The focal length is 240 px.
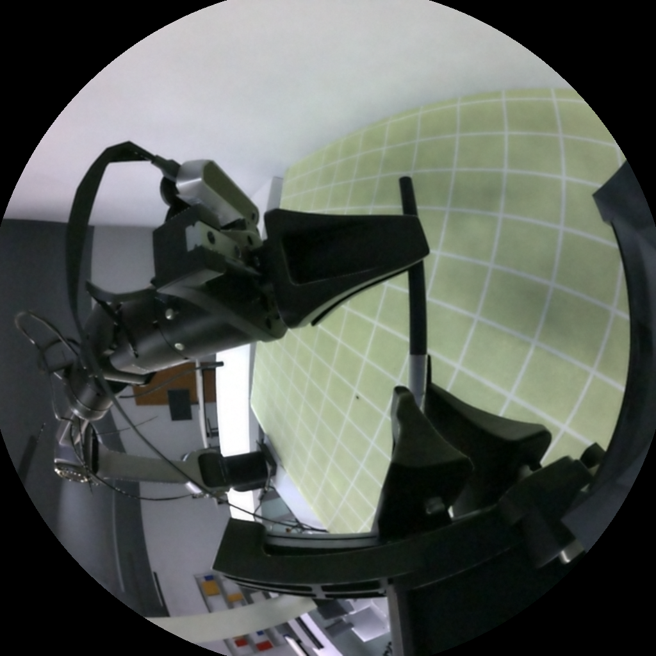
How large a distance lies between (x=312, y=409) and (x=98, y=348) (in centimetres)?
27.8

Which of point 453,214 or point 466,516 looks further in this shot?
point 453,214

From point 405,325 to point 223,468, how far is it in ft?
1.45

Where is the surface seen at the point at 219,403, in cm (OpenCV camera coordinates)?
(-55.7, 38.6, 108.5)

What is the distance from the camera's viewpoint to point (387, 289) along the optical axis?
21.9 centimetres

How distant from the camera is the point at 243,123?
25.2 cm

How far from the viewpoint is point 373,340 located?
23.3 cm

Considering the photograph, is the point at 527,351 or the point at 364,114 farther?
the point at 364,114

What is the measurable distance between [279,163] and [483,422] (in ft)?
1.81

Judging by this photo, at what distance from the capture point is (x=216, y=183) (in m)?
0.11

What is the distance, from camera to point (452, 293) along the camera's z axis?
16.3 centimetres

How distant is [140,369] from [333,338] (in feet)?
0.69

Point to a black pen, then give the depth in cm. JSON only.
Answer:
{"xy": [418, 286], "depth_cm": 10.8}

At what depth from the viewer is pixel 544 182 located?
3.56 inches

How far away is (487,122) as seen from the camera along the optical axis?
11.1 cm

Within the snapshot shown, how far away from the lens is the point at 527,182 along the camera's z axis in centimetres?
10.1

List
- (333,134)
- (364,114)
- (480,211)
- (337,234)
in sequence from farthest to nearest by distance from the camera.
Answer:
(333,134)
(364,114)
(480,211)
(337,234)

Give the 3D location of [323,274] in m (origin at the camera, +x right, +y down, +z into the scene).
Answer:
(-0.002, -0.024, 0.106)
